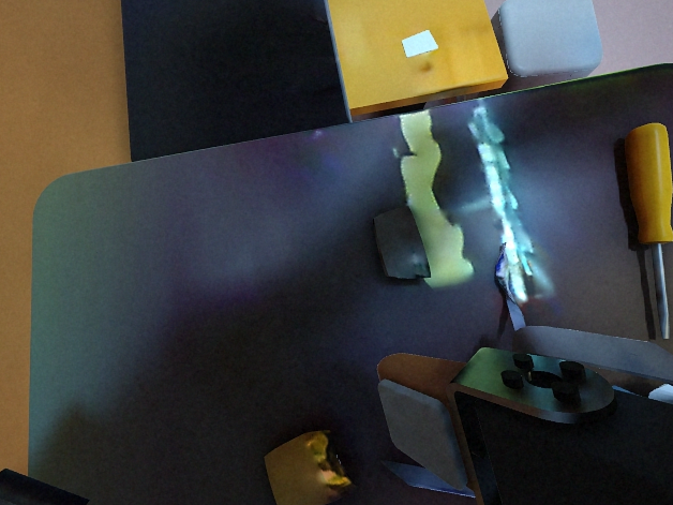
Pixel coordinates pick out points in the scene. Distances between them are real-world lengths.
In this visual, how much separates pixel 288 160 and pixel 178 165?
84 mm

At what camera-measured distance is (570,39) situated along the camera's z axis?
0.629m

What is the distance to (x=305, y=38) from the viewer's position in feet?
0.872

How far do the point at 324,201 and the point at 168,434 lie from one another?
185 millimetres

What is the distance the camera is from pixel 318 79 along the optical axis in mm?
259

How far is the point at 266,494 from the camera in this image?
0.440 ft

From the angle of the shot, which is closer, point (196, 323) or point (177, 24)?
point (196, 323)

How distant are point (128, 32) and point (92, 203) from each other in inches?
11.33

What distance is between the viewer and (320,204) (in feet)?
0.503

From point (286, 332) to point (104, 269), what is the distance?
14.1 centimetres

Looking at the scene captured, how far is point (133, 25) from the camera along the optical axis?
28.2 cm

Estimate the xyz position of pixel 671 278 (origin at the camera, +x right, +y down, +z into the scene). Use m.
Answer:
(0.205, 0.016, 0.136)

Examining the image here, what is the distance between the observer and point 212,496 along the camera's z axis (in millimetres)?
135

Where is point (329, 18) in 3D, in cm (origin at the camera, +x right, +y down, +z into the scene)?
(-0.9, -30.4, 28.6)

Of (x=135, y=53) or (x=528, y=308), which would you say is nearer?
(x=528, y=308)

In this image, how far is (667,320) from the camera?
12.8 centimetres
